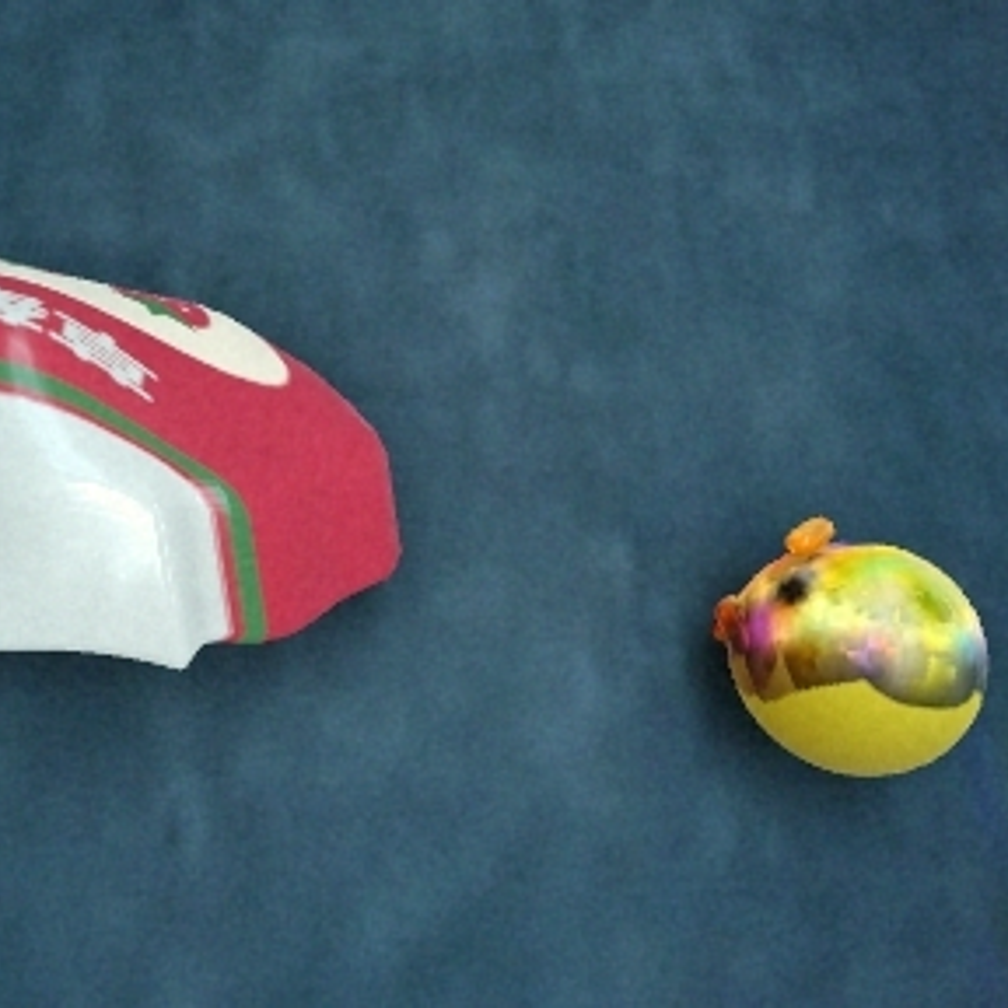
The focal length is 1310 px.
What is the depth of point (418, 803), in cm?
19.8
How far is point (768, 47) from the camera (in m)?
0.264
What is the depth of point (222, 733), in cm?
19.7
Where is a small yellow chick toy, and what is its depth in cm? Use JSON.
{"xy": [824, 645], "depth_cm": 18.4}
